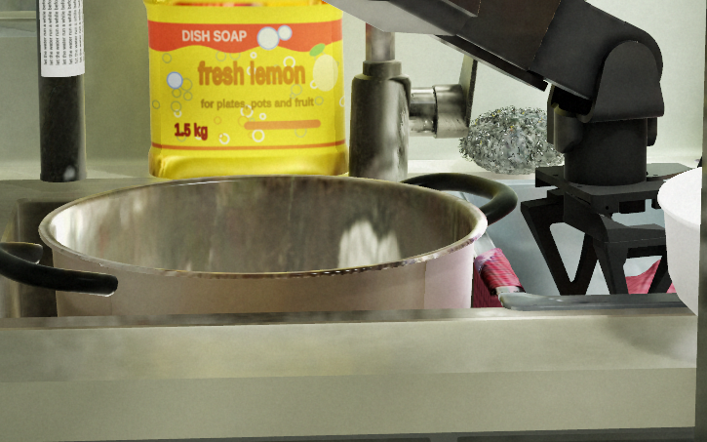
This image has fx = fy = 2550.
Which is closer: the sink @ (39, 313), the pink checked rag @ (496, 278)? pink checked rag
Which is closer: pixel (342, 316), the tap @ (455, 104)? pixel (342, 316)
Which is closer: pixel (310, 297), the black cylindrical tube @ (60, 137)? pixel (310, 297)
Which is closer: pixel (512, 19), pixel (174, 11)? pixel (512, 19)
Tell me the distance from the viewpoint to pixel (498, 251). (in feet) Roughly is fine. Number only. 6
Estimate how far the tap @ (455, 104) lies from the sink @ (39, 313) in the physical scene. (in feet) Roughly is fine. Number only. 1
I'd like the distance from the camera to pixel (515, 236). (in feet) Roughly is fine. Number only. 6
